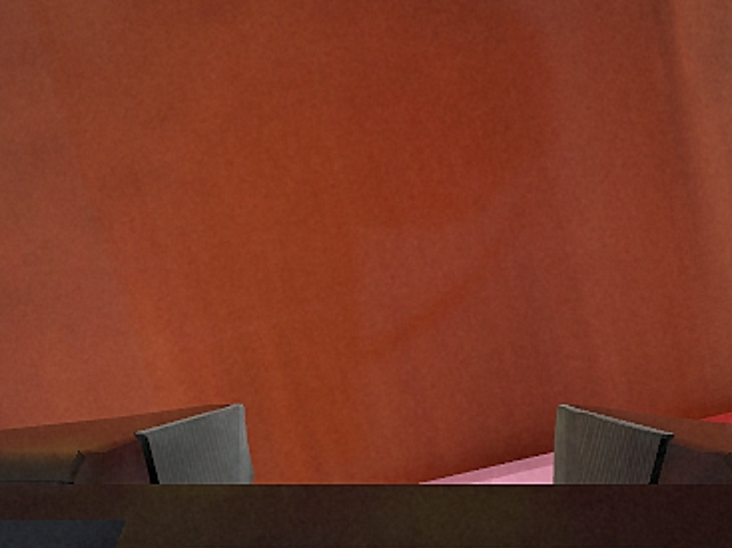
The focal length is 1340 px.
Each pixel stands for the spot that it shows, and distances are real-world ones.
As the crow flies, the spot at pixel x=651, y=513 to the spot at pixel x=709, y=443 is 2 centimeters.
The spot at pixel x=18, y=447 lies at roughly 10 centimeters from the camera.
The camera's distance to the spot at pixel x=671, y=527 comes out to 9 centimeters.
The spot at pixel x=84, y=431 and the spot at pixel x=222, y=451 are 3 centimeters apart.
